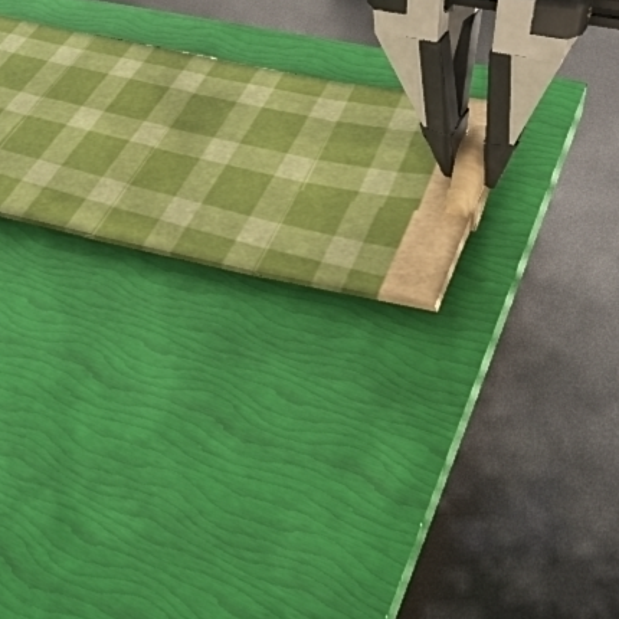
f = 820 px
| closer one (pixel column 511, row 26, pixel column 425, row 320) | Pixel column 511, row 26. |
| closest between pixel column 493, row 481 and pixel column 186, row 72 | Pixel column 493, row 481. |
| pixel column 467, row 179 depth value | 338 mm. |
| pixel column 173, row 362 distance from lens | 341 mm. |
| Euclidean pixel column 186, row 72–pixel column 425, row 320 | 197 mm. |
